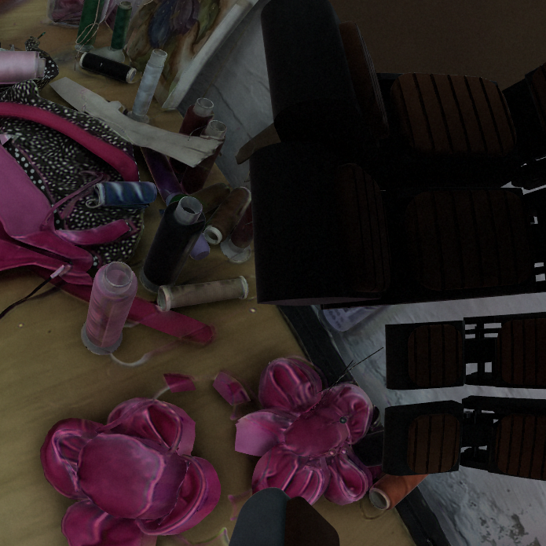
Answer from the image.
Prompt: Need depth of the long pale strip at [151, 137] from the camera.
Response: The long pale strip at [151, 137] appears at a camera distance of 9.5 inches.

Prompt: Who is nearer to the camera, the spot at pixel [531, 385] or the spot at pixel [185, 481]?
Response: Comparing the spot at pixel [531, 385] and the spot at pixel [185, 481], the smaller distance from the camera belongs to the spot at pixel [531, 385].

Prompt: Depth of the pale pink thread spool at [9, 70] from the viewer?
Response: The camera is separated from the pale pink thread spool at [9, 70] by 7.3 inches.

